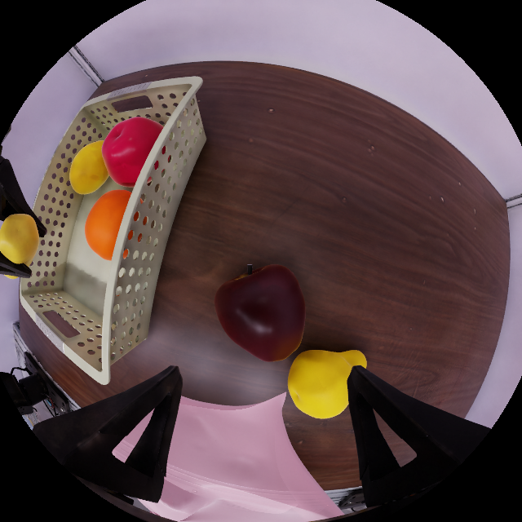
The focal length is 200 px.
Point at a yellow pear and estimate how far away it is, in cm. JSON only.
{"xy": [317, 393], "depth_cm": 12.3}
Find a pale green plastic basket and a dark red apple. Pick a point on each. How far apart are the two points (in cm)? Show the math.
Pale green plastic basket: at (118, 303), depth ≈ 12.7 cm
Dark red apple: at (267, 296), depth ≈ 12.3 cm
Gap in the image plane ≈ 12.0 cm
Depth gap = 12.7 − 12.3 = 0.4 cm
Straight-line distance = √(gap in the image plane² + depth gap²) = √(12.0² + 0.4²) = 12.0 cm
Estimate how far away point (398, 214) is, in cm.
19.5
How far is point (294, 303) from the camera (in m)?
0.130
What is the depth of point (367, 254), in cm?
19.3
